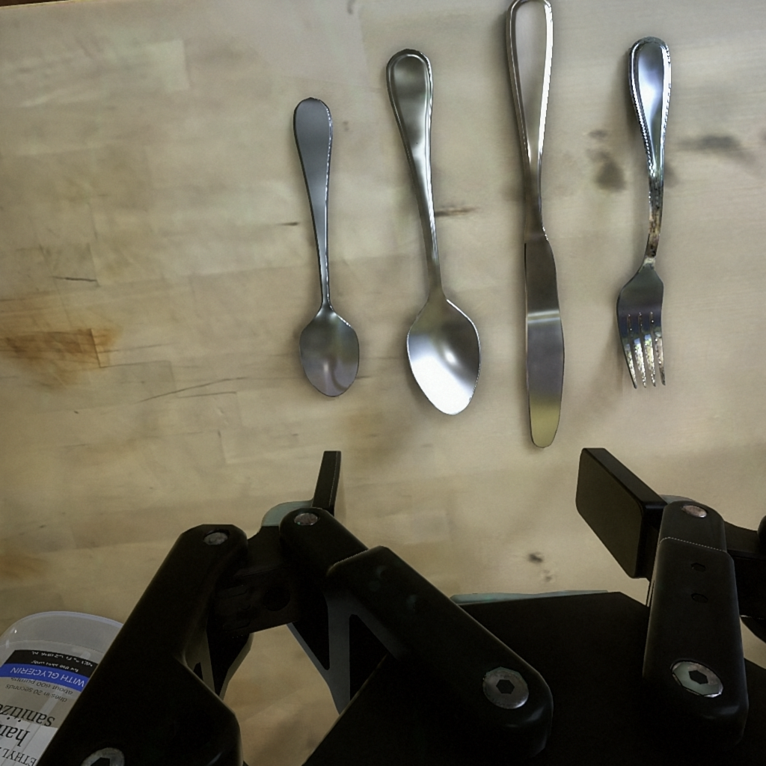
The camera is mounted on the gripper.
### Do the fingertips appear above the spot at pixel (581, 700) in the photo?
Yes.

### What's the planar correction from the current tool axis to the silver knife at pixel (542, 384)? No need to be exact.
Right by 0.08m / down by 0.02m.

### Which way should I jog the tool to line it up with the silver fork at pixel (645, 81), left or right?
Right.

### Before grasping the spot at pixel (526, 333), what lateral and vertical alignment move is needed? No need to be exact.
Right by 0.07m / up by 0.01m.

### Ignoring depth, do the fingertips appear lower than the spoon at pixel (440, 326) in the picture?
Yes.

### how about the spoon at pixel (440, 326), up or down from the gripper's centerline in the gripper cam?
Up.

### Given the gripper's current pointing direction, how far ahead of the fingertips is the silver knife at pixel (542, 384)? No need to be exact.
Roughly 0.15m.

